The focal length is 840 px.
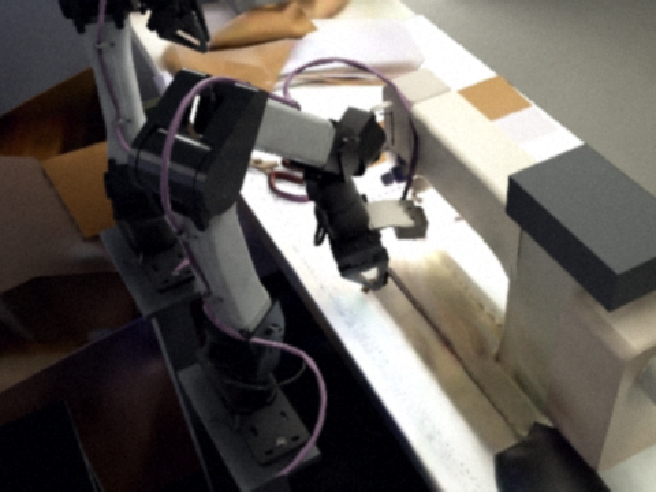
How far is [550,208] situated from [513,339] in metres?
0.24

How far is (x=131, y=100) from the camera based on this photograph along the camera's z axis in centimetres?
113.0

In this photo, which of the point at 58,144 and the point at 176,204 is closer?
the point at 176,204

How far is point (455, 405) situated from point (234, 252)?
368 millimetres

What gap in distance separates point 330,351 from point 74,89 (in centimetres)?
87.3

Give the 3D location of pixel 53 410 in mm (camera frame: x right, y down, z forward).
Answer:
(-473, 284, 1454)

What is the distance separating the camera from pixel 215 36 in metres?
1.70

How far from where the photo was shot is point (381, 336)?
113.9 centimetres

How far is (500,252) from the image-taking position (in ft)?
3.29

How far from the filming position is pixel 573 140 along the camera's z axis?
55.26 inches

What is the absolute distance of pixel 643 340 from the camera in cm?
82.1

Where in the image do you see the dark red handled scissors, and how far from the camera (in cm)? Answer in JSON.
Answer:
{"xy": [272, 178], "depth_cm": 137.7}

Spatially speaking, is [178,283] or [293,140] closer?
[293,140]

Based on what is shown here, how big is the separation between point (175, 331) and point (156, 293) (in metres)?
0.15

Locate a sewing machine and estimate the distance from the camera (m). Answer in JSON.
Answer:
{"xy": [515, 239], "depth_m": 0.951}

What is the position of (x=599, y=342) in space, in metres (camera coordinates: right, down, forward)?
(0.269, 0.095, 0.839)

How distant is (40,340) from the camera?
66.88 inches

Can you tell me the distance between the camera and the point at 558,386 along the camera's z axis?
3.118ft
